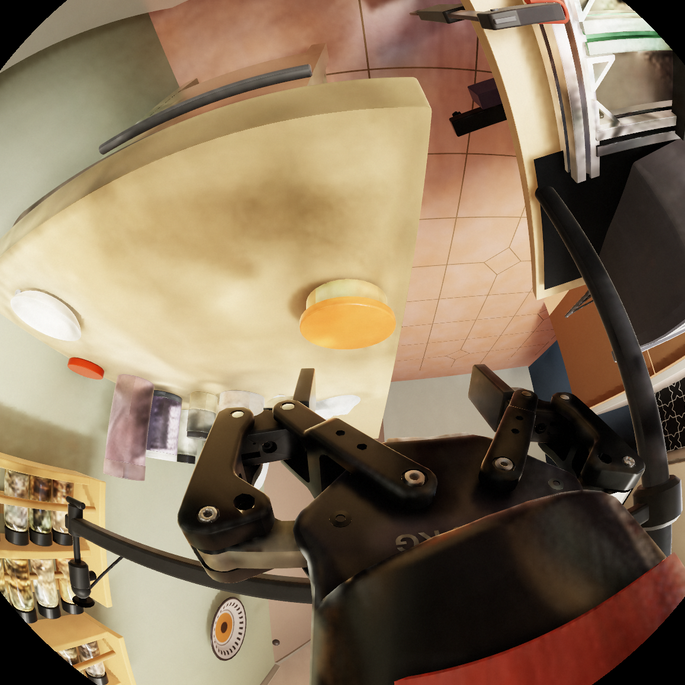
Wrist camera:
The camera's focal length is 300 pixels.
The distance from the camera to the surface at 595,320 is 1284 mm.
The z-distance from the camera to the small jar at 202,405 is 489 mm.
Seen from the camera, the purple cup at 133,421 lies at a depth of 400 mm.
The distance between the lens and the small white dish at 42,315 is 229 mm.
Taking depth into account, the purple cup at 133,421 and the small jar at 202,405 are 133 mm apart.
